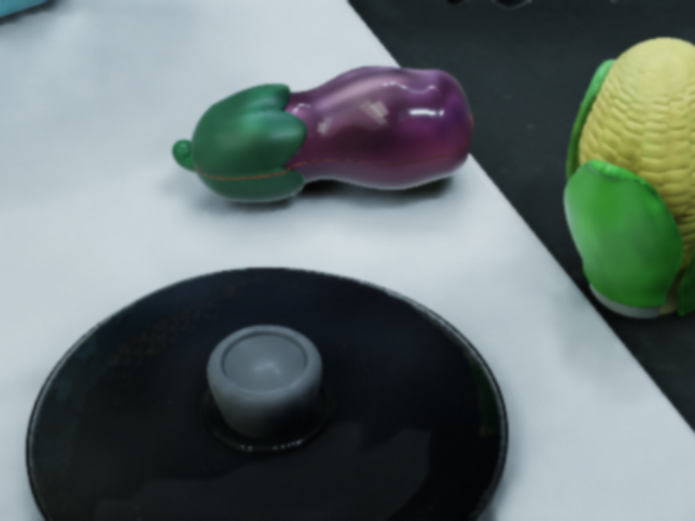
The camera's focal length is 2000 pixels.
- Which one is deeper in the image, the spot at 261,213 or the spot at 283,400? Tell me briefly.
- The spot at 261,213 is the farther one.
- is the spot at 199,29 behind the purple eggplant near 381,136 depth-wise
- Yes
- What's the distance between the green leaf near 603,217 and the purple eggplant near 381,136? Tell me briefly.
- Roughly 7.2 centimeters.
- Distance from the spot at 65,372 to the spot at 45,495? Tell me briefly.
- Roughly 3.9 centimeters.
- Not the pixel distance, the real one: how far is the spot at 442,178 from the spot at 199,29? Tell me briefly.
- I get 10.6 centimeters.
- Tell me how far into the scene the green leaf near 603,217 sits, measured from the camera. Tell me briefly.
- I'd estimate 49.5 centimeters.
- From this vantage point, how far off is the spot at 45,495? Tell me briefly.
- 46.8 centimeters, roughly.
